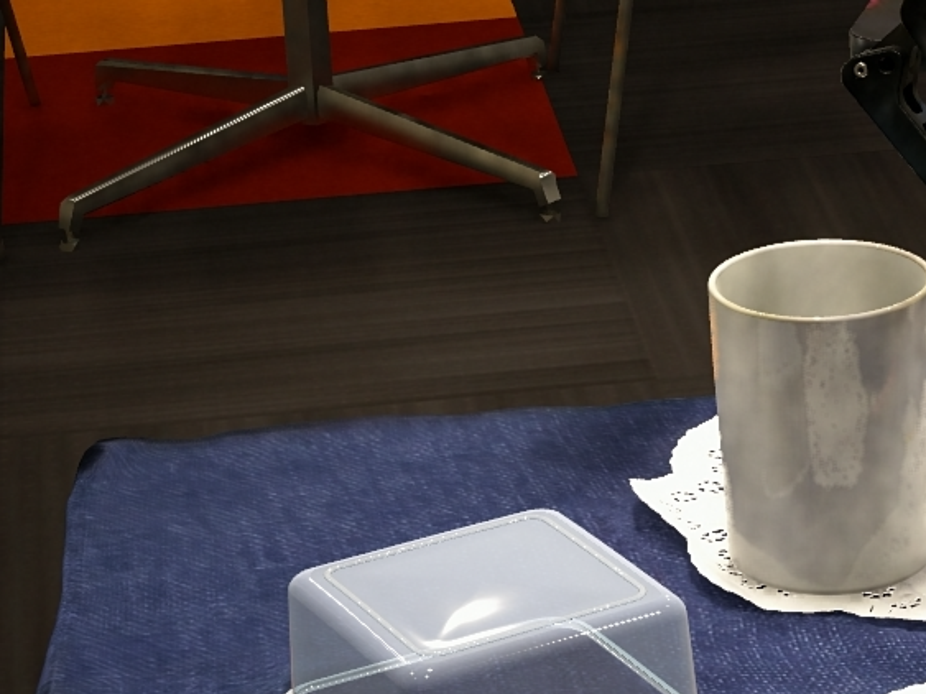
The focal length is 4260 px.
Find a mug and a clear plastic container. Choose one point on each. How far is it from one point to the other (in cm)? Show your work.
Mug: at (844, 403), depth ≈ 167.3 cm
Clear plastic container: at (528, 670), depth ≈ 155.2 cm
Offset across the image ≈ 15.6 cm
Depth offset = 167.3 - 155.2 = 12.1 cm
Total distance = √(offset across the image² + depth offset²) = √(15.6² + 12.1²) = 19.7 cm
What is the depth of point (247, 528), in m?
1.81
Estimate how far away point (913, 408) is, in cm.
169.0
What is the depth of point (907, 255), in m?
1.72
